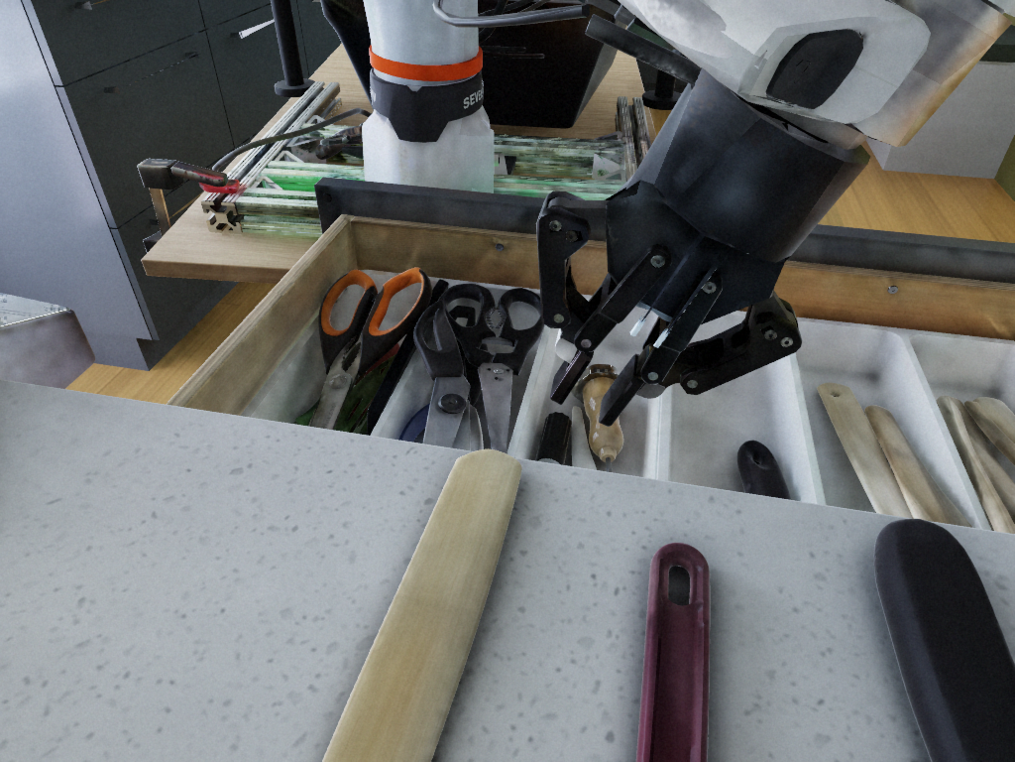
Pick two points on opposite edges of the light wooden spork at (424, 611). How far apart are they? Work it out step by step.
Physical size ~ 2.8 cm
Endpoints: (393, 598), (475, 633)
Apparent size = sqrt((475 - 393)**2 + (633 - 598)**2) = 89 px
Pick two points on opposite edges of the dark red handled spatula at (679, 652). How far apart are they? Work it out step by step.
Physical size ~ 1.9 cm
Endpoints: (644, 651), (709, 654)
Apparent size = sqrt((709 - 644)**2 + (654 - 651)**2) = 65 px
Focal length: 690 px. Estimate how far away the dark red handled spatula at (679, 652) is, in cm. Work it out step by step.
Depth = focal length * physical size / apparent size = 690 * 1.9 / 65 = 20.2 cm
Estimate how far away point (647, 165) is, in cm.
28.1
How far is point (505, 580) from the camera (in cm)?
23.4
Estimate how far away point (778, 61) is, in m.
0.189
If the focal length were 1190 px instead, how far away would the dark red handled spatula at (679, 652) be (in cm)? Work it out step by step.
Depth = focal length * physical size / apparent size = 1190 * 1.9 / 65 = 34.8 cm
